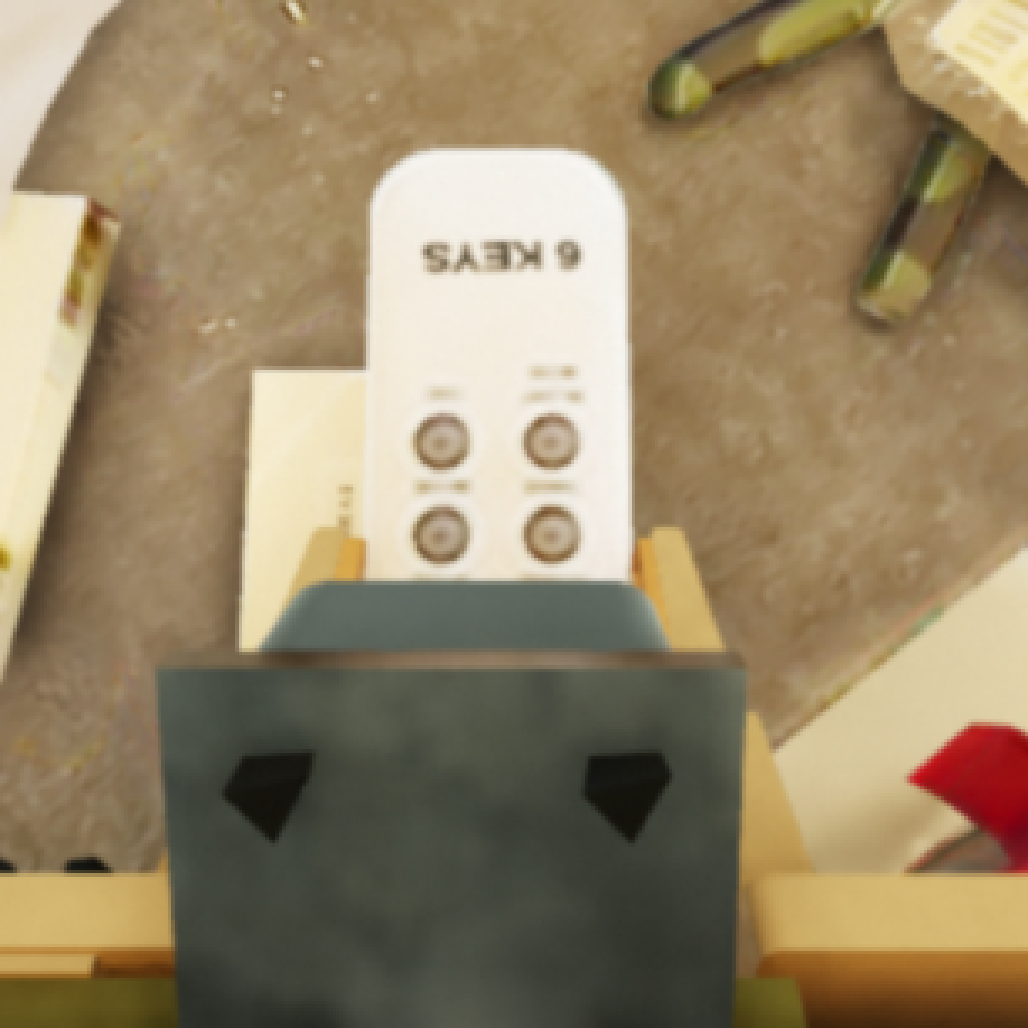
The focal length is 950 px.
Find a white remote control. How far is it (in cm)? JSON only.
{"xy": [539, 472], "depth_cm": 13.3}
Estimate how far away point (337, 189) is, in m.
0.239
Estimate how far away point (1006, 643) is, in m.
0.499
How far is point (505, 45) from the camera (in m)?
0.245
